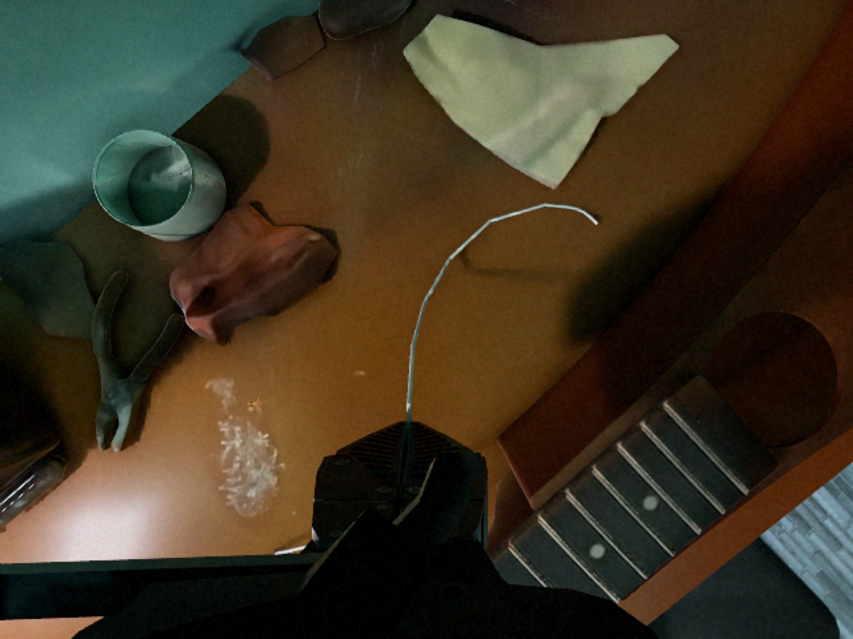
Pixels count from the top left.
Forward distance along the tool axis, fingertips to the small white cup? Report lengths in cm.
approximately 7.6 centimeters
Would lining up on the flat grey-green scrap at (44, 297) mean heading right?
no
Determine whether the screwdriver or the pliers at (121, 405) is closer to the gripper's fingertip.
the pliers
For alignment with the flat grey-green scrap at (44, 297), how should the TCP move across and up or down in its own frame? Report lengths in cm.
left 23.4 centimeters, up 7.1 centimeters
